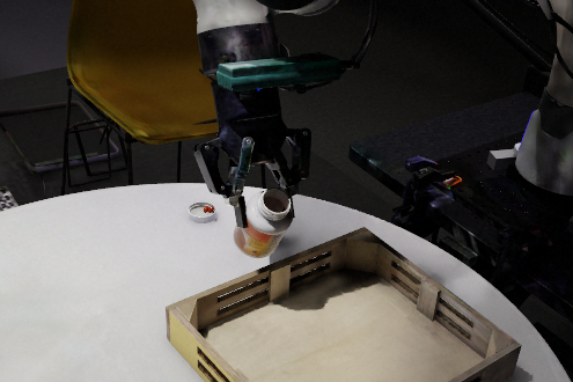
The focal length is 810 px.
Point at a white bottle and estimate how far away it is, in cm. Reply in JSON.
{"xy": [259, 217], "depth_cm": 92.3}
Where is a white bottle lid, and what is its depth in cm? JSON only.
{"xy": [195, 207], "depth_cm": 116.7}
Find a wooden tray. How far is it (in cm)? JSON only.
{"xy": [361, 353], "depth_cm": 95.7}
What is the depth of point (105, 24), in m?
2.136
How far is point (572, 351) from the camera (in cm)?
227.8
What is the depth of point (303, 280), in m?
1.046
